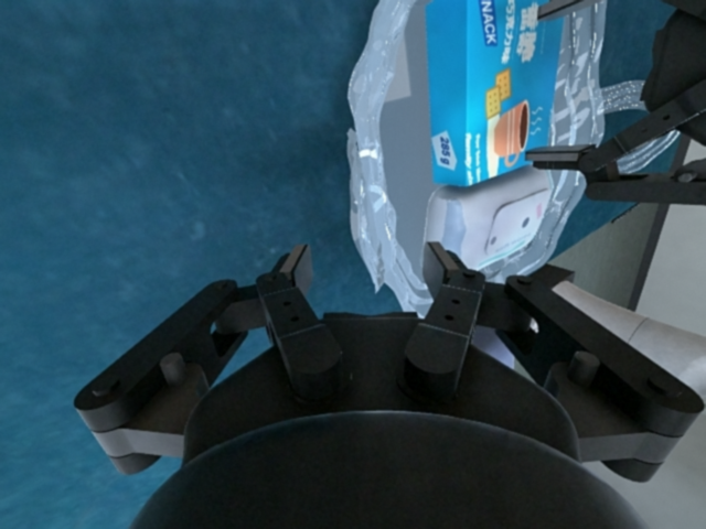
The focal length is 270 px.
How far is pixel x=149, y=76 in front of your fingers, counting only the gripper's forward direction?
74 millimeters

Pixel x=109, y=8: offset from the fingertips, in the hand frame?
left: 157 millimeters; up: 133 millimeters; forward: 71 millimeters

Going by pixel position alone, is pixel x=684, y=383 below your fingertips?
yes

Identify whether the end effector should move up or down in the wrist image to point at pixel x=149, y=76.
up

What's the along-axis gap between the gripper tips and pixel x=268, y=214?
102 millimeters

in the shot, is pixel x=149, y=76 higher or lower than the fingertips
higher

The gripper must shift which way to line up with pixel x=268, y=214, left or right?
left

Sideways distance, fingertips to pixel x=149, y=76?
left: 147 millimeters

